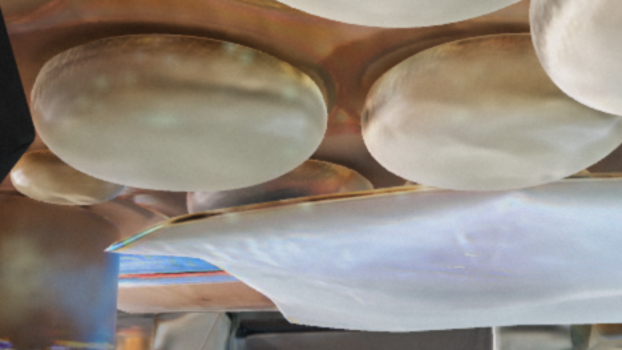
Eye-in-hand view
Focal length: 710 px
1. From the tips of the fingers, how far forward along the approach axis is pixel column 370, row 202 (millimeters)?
Roughly 175 mm
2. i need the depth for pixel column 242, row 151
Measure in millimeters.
Roughly 246 mm
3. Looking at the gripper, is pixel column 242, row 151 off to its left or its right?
Left
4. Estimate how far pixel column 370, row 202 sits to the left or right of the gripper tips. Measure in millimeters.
Left: 7 mm
